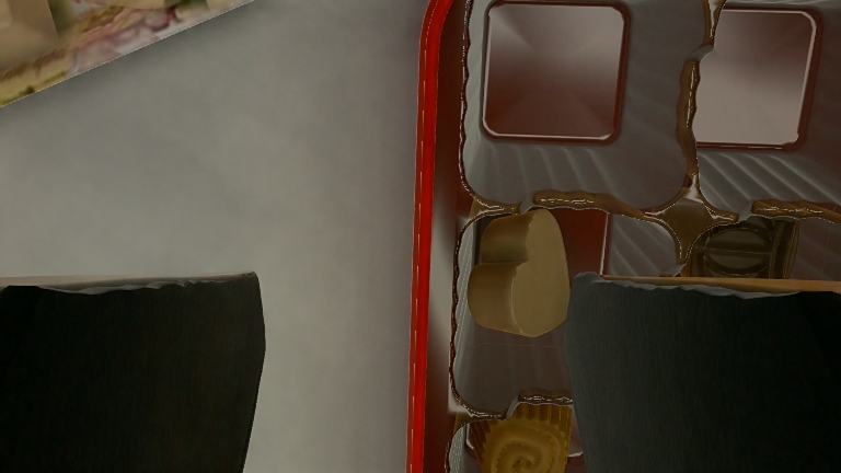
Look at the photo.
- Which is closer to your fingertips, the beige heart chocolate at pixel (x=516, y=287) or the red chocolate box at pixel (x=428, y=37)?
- the red chocolate box
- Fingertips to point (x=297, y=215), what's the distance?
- 12 centimeters
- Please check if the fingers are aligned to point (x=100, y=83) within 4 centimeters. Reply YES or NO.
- NO
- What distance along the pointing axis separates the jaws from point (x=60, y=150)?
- 10 centimeters
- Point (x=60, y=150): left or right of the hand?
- left
